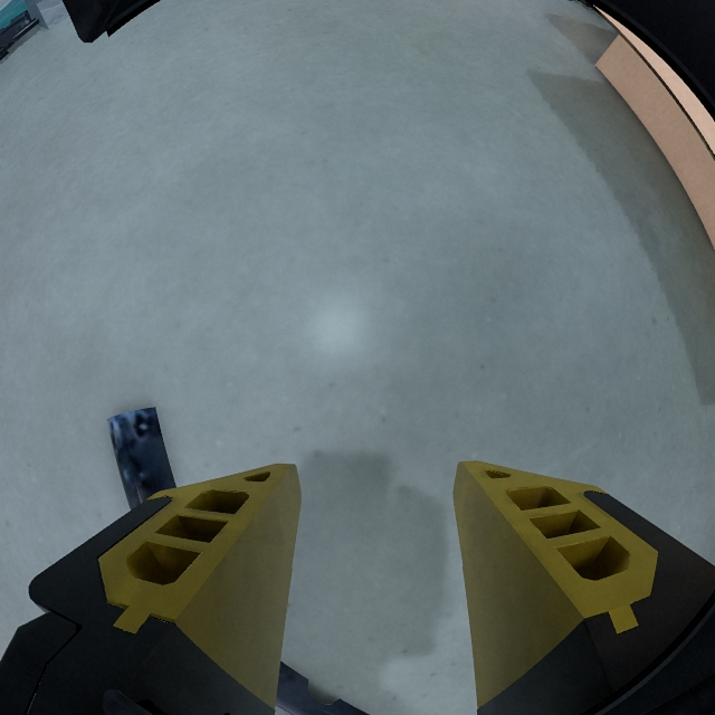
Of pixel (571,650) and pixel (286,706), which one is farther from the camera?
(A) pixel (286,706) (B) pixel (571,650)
A
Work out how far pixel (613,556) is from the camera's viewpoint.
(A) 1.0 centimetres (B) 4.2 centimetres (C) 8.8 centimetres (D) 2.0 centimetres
B
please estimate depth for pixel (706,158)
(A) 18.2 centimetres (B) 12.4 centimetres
A
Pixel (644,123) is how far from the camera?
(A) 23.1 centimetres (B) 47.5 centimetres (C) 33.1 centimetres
A
